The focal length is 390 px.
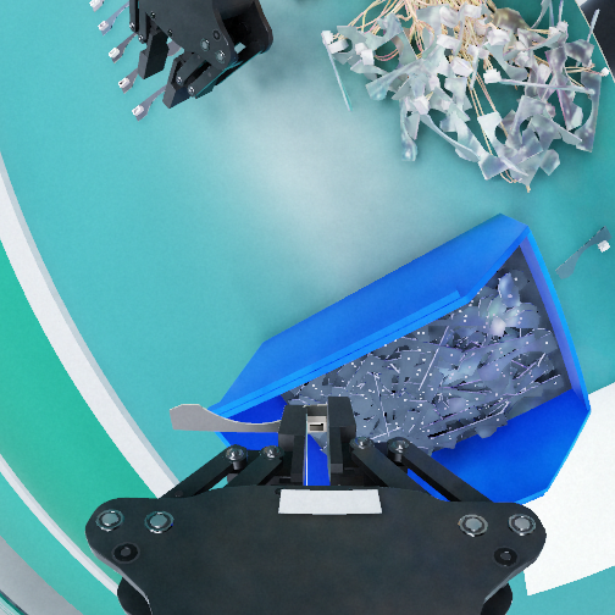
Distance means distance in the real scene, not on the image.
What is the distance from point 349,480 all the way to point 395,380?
0.474ft

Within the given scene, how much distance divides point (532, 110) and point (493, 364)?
142 millimetres

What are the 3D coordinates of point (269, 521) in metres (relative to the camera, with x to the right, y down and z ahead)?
(-0.007, 0.040, 0.065)

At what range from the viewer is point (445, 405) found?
22.1 cm

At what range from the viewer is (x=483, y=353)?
0.203 metres

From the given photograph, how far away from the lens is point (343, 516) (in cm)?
6.6

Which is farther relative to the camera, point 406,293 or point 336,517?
point 406,293

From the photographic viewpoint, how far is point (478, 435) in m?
0.229

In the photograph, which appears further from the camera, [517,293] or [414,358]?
[414,358]

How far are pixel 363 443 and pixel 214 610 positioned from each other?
60 millimetres

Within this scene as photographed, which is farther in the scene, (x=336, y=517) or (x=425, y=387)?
(x=425, y=387)

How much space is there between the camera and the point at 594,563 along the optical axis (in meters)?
0.289

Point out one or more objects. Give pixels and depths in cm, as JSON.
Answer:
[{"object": "flat gray-brown strip", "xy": [178, 417], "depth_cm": 12.8}]

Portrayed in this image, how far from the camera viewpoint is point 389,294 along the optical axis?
19.4 cm

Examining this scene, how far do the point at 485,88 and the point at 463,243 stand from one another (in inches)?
3.57

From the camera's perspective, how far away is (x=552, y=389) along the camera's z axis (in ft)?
0.661

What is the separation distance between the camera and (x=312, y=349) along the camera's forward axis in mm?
188

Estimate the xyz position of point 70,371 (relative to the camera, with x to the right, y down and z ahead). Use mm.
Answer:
(-231, 61, 322)
